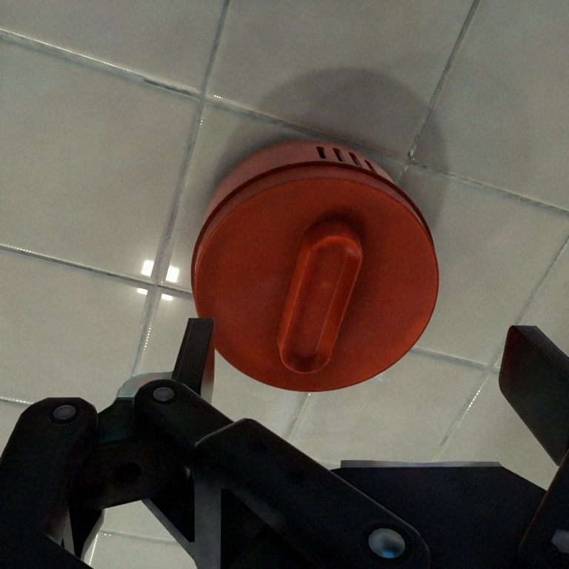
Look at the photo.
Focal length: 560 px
Query: What's the camera depth reading for the red round container @ x=315, y=227?
Result: 251 mm.
Query: How far back from the lens is the surface at x=551, y=352?
Result: 145 mm.
Query: Is the surface at x=83, y=296 more in the foreground than the surface at x=278, y=113? Answer yes or no.
Result: No.
Query: Would the surface at x=399, y=2 be more than 140 mm from the camera in this shot? Answer yes or no.
Result: Yes.
Query: Camera distance of the surface at x=490, y=250?
Result: 330 mm.
Query: what is distance of the surface at x=298, y=148 to the camera
Result: 277 mm.
Query: Quick one: depth of the surface at x=258, y=116?
Result: 286 mm.
Query: Distance of the red round container @ x=315, y=227 relative to the surface at x=551, y=352?
Result: 127 mm.
